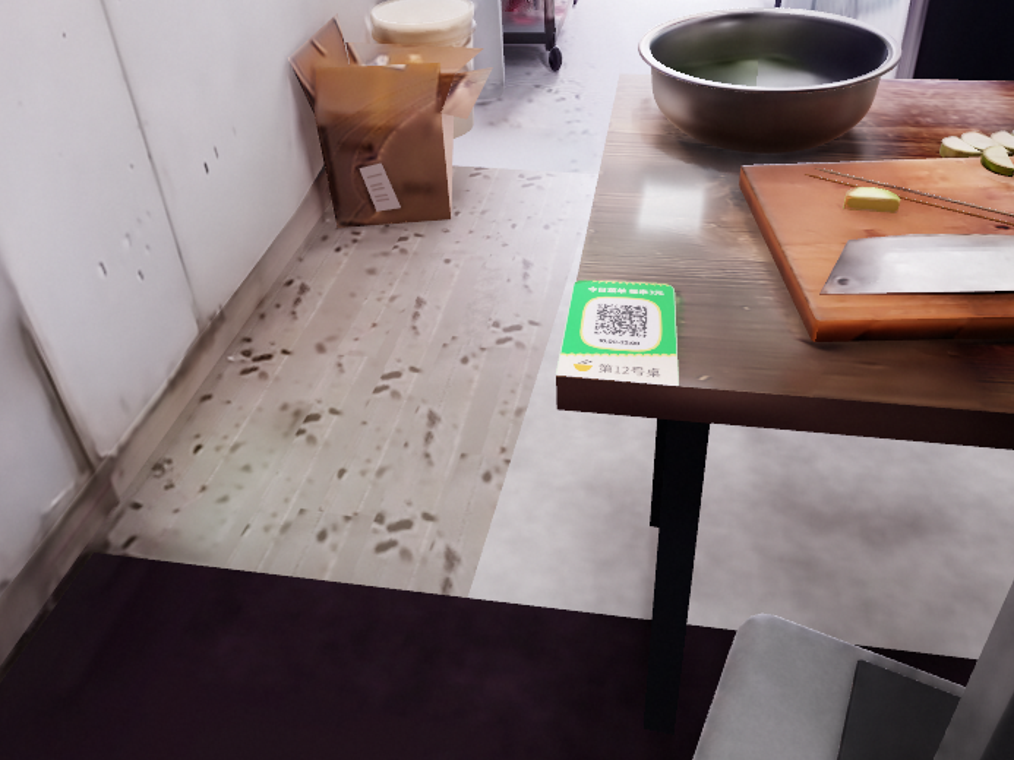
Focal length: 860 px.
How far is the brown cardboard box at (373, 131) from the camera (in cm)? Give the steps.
Actual size ≈ 50.3 cm
Edges: (350, 226), (395, 43)
Size in the image = √((395 − 350)² + (226 − 43)²) = 188 px
Depth = focal length × actual size ÷ size in the image = 860 × 50.3 ÷ 188 = 230.1 cm
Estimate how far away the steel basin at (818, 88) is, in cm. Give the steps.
Actual size ≈ 22.5 cm
Edges: (651, 80), (879, 80)
Size in the image = 879 − 651 = 228 px
Depth = focal length × actual size ÷ size in the image = 860 × 22.5 ÷ 228 = 84.9 cm
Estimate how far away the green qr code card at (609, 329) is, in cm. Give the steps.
Actual size ≈ 8.3 cm
Edges: (565, 325), (675, 335)
Size in the image = √((675 − 565)² + (335 − 325)²) = 110 px
Depth = focal length × actual size ÷ size in the image = 860 × 8.3 ÷ 110 = 64.9 cm
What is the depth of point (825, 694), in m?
0.97
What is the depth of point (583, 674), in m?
1.21
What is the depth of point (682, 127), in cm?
91.3
